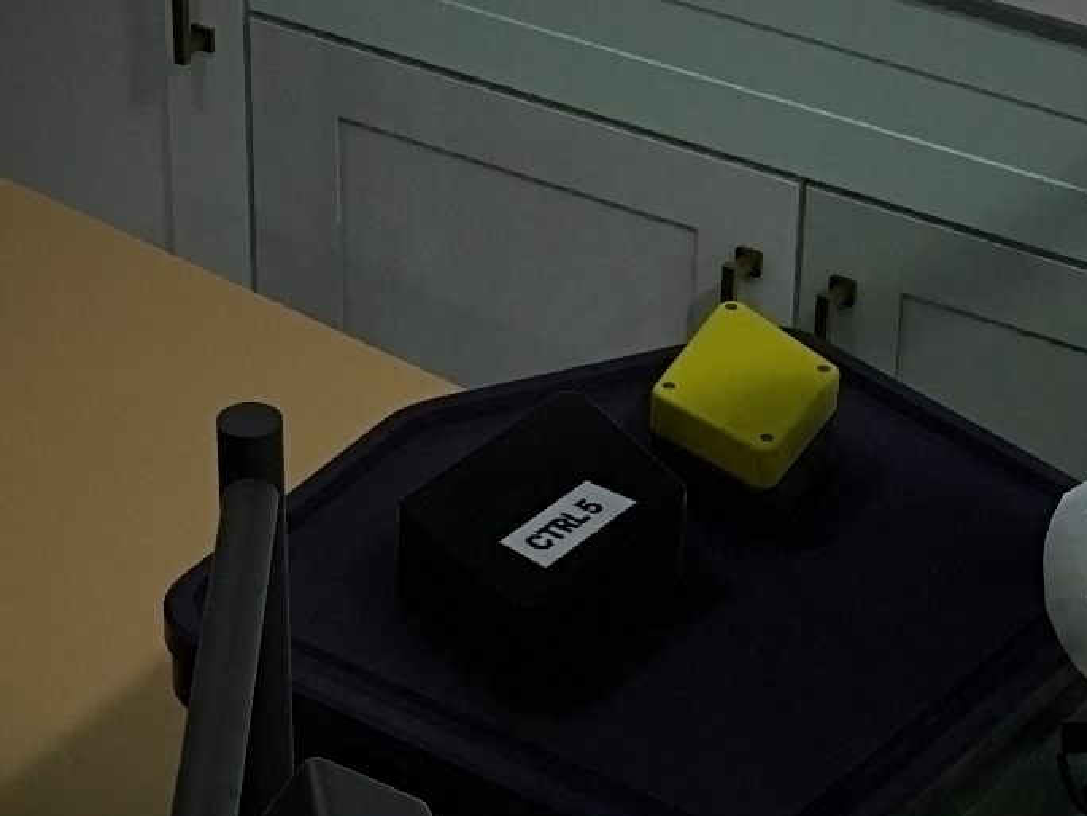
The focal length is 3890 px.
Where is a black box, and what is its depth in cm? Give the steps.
Position in the image: (550, 525)
Opposite edges: (428, 626), (649, 452)
Apparent size = √((649 − 428)² + (626 − 452)²) = 281 px
Physical size ≈ 13.3 cm
Depth = focal length × physical size ÷ apparent size = 3890 × 13.3 ÷ 281 = 184.1 cm
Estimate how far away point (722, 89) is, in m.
2.603
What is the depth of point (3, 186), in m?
2.470
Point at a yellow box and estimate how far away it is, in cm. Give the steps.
Position in the image: (758, 458)
Opposite edges: (670, 365), (817, 478)
Apparent size = √((817 − 670)² + (478 − 365)²) = 185 px
Physical size ≈ 9.0 cm
Depth = focal length × physical size ÷ apparent size = 3890 × 9.0 ÷ 185 = 189.2 cm
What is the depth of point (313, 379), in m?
2.299
